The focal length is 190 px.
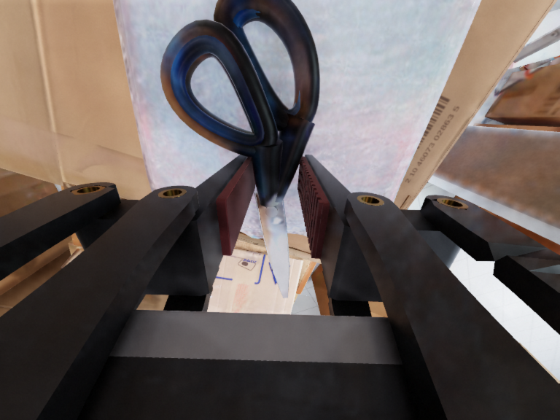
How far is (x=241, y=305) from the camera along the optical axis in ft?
2.254

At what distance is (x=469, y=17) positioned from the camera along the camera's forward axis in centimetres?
12.5

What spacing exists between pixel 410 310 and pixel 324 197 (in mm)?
44

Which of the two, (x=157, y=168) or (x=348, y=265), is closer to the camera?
(x=348, y=265)

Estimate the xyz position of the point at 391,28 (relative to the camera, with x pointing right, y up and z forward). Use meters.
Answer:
(0.070, 0.115, 0.123)

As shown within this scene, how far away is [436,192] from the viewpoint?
1.526 meters

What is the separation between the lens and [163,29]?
12.2cm

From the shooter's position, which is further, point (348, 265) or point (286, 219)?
point (286, 219)

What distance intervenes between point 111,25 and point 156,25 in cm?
11.7

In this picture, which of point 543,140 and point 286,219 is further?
point 543,140

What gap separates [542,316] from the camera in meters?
0.024

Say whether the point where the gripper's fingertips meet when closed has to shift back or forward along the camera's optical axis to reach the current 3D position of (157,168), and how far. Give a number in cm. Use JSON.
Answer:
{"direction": "forward", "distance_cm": 4.1}

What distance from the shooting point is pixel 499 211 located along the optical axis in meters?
0.404

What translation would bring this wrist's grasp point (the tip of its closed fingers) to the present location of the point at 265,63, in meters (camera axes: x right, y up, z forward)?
(-0.007, 0.073, 0.007)

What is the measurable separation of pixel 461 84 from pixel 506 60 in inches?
1.63

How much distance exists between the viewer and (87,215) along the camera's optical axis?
0.039 metres

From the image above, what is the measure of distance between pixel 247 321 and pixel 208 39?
0.104 m

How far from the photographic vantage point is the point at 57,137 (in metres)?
0.228

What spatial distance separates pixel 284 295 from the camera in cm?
16.4

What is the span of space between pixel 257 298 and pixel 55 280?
0.736 metres

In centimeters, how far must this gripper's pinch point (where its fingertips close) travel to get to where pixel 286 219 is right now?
7.9

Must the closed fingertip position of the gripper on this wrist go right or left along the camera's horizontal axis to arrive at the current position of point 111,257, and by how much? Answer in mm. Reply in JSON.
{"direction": "left", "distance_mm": 20}

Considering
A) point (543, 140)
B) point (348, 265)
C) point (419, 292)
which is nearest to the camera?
point (419, 292)

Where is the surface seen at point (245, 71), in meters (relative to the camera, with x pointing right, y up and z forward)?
(-0.015, 0.061, 0.085)

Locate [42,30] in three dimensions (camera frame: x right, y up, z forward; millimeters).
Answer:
(-224, 169, 184)

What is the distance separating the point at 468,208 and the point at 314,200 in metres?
0.038

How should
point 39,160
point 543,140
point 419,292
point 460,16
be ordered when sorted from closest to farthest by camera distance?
point 419,292 < point 460,16 < point 39,160 < point 543,140
